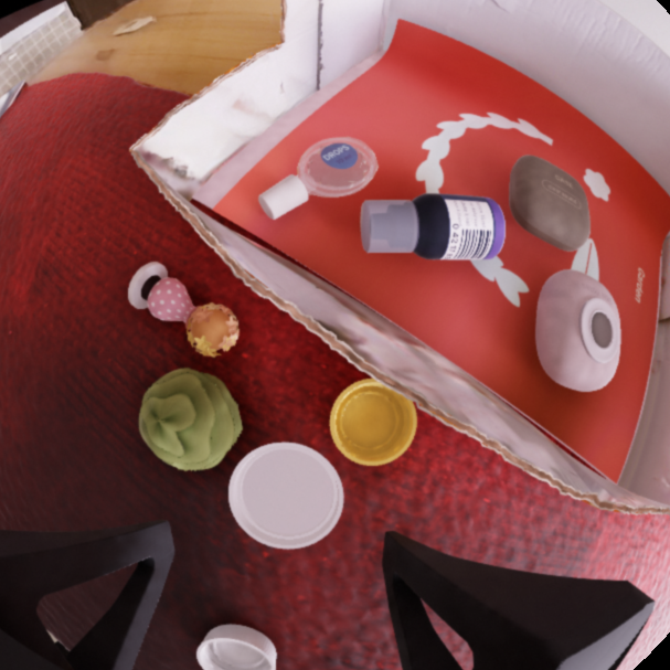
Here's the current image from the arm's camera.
> Less than 0.2 meters from the camera: is that where the dark purple bottle at pixel 468,223 is?
a) No
b) Yes
b) Yes
> What's the distance to the white round lid at pixel 266,519 from the camera position?
a) 0.079 meters
b) 0.114 meters
b) 0.114 meters
> Where along the depth axis is the spot at 120,528, counting from the camera?
a) 0.062 meters
b) 0.029 meters
a) 0.062 meters
> So how far is the green swirled ornament at pixel 204,422 from the yellow bottle cap at pixel 378,439?
a) 0.113 meters
b) 0.066 meters
c) 0.196 meters
b) 0.066 meters
> Give me the depth of the orange cardboard box at pixel 321,2.
a) 0.157 meters
b) 0.105 meters
b) 0.105 meters
> Check whether the distance from the camera to the yellow bottle cap at pixel 378,439 is below 0.05 meters.
a) Yes
b) No
b) No
> How much distance separates the camera from the green swirled ornament at pixel 204,422?
a) 0.096 meters
b) 0.187 meters
a) 0.096 meters
> depth of the spot at 615,439
a) 0.124 meters
b) 0.074 meters
a) 0.124 meters
